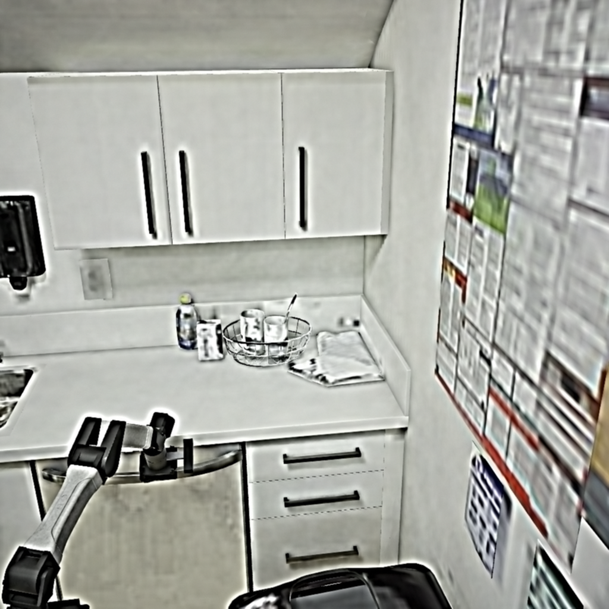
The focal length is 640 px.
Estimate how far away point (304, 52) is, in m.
2.047
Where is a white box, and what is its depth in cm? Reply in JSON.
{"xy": [207, 336], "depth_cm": 225.8}
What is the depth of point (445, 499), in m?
1.639
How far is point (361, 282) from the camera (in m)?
2.455
